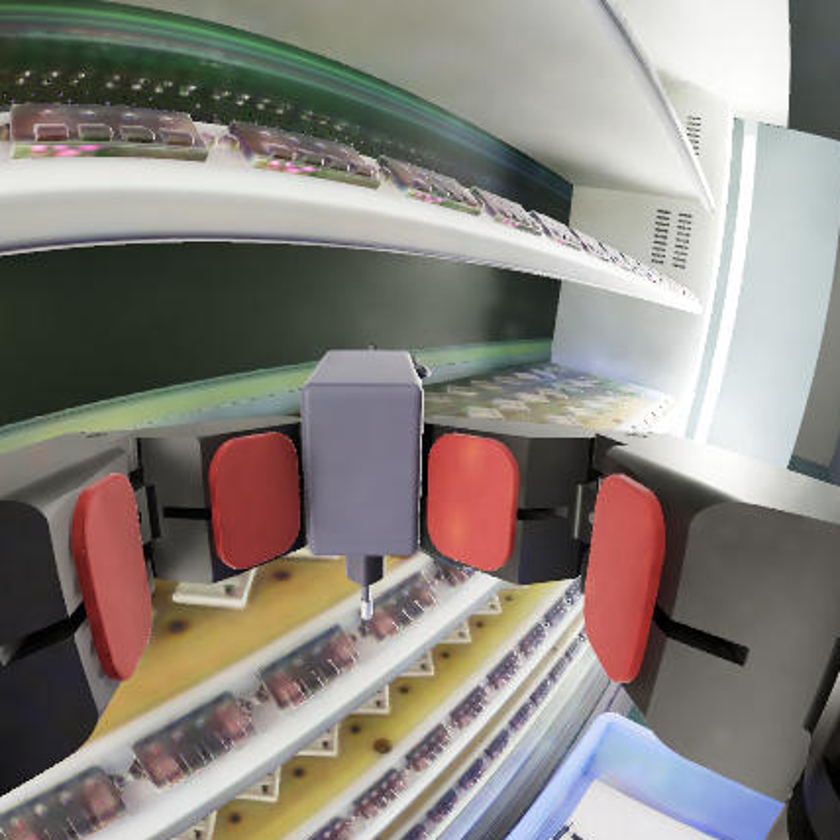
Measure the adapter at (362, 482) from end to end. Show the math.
True size ≈ 9.3 cm
Edge pixels: (362, 351), (362, 615)
Apparent size = 615 − 351 = 264 px
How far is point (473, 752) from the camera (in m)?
0.69
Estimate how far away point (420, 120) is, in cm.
57.1
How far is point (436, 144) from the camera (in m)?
0.61
